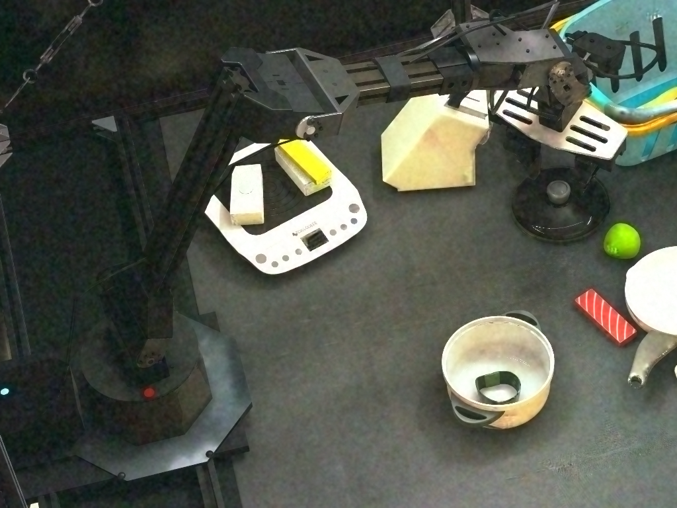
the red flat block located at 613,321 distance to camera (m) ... 2.08
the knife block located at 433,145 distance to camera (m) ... 2.17
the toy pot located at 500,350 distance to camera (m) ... 2.07
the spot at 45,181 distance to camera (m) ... 2.29
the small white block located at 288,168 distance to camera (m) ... 2.21
